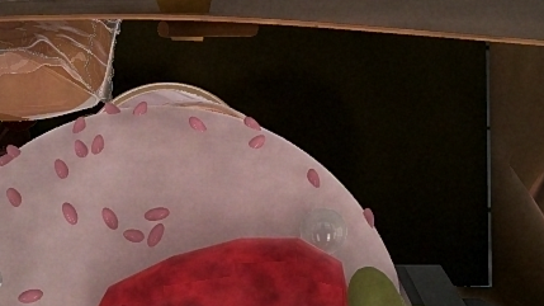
dist the spot at (287, 269) to the spot at (259, 206) (inches): 0.6
d(the spot at (31, 187), the spot at (57, 246)) (inches): 0.3
true distance the spot at (162, 179) to the spot at (121, 116) (inches): 0.5
